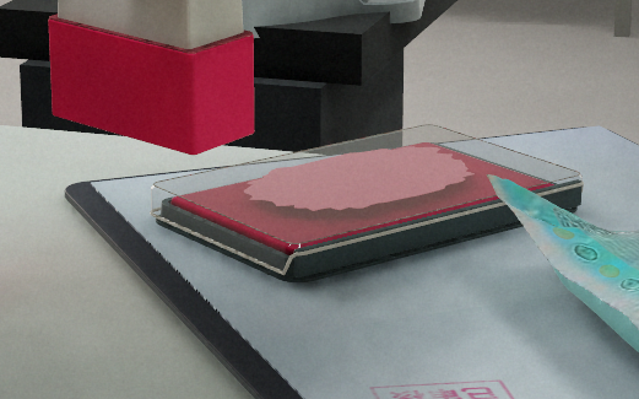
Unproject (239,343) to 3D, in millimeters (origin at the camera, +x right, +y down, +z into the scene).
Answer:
(-23, 41, 581)

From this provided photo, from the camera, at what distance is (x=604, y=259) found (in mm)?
569

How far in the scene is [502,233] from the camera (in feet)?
2.20

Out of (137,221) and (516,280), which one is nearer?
(516,280)

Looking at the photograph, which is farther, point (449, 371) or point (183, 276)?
point (183, 276)

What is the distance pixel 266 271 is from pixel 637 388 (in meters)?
0.13

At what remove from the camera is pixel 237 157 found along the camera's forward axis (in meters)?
0.77

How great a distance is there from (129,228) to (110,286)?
4.5 cm

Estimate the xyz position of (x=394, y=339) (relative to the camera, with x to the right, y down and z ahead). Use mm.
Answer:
(21, 40, 581)

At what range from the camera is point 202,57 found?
0.37 meters

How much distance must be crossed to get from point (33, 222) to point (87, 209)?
1.9 cm

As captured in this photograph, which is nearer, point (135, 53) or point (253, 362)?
point (135, 53)

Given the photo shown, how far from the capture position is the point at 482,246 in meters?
0.66

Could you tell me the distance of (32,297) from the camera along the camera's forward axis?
62.6cm

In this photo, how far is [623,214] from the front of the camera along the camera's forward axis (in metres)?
0.69

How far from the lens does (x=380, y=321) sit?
1.950 feet

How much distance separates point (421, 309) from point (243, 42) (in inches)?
9.41

